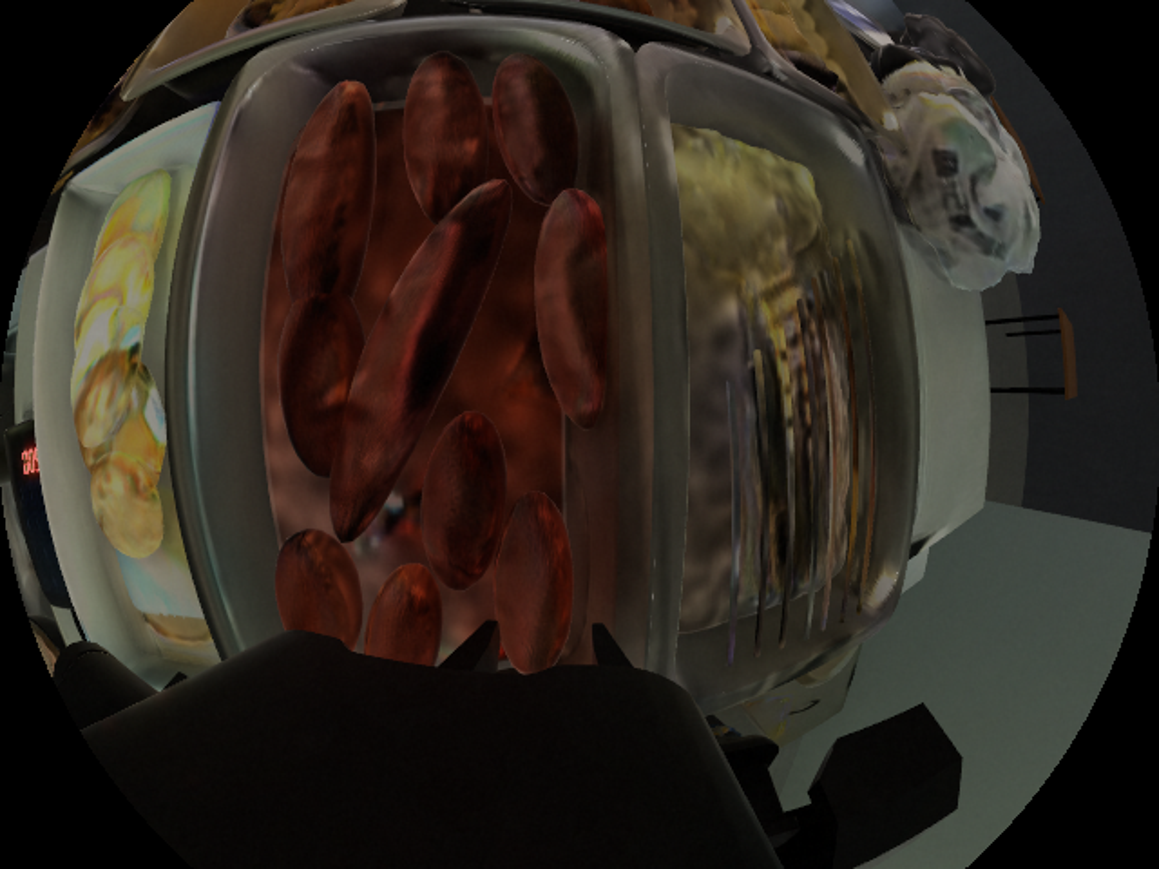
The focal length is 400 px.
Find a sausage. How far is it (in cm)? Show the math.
Pixel: (524, 592)
Edges: (492, 582), (574, 582)
Size in pixels = 574 − 492 = 82 px
Actual size ≈ 3.0 cm
Depth = focal length × actual size ÷ size in pixels = 400 × 3.0 ÷ 82 = 14.6 cm
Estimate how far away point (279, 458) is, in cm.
13.1
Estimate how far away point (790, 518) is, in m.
0.165
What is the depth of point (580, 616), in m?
0.159
